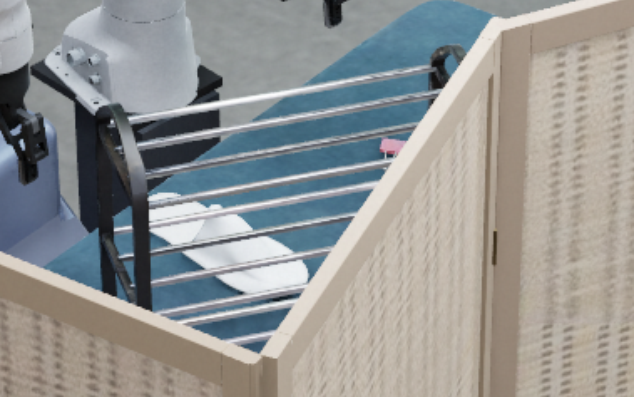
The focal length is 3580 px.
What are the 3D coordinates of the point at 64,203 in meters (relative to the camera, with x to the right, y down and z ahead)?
(-0.343, 0.007, 4.868)

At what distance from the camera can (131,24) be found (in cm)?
473.1

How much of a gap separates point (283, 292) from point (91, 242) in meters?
0.461

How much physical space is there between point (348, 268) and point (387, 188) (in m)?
0.098

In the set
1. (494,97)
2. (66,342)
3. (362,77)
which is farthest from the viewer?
(362,77)

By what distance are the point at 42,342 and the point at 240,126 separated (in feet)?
4.130

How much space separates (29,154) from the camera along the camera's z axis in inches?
162.52

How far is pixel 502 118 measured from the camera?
3259 mm

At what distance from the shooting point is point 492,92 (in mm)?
3223

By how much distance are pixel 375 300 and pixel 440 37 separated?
76.47 inches

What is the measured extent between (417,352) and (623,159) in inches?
12.12

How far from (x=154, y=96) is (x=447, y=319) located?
1.574 metres

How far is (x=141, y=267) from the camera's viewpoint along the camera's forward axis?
161.75 inches

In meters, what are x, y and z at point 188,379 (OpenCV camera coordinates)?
(-0.103, 0.145, 2.874)

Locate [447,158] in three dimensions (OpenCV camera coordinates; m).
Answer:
(0.115, -0.035, 3.153)

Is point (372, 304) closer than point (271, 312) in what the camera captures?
Yes

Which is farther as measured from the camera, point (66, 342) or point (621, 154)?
point (621, 154)

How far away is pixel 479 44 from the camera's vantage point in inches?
125.35

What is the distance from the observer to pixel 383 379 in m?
3.125

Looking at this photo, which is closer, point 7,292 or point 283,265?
point 7,292

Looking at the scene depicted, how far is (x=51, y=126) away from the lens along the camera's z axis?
475.7cm

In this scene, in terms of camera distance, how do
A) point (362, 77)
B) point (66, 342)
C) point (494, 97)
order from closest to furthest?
point (66, 342) → point (494, 97) → point (362, 77)

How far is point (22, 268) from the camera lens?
9.572 feet
